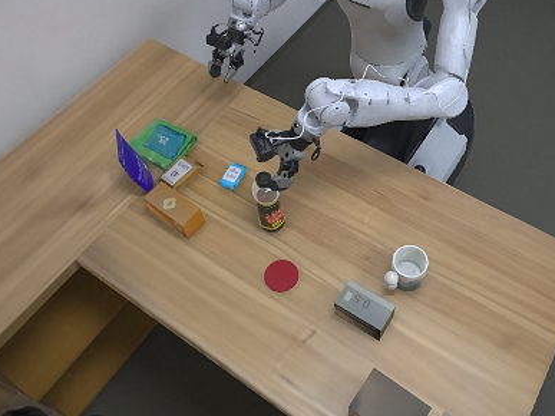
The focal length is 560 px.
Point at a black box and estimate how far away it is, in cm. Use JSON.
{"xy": [363, 309], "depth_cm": 135.1}
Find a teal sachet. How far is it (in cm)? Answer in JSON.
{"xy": [169, 144], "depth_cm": 170.3}
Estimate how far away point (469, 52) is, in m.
1.379
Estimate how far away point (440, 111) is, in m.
1.315
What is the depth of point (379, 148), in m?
2.308
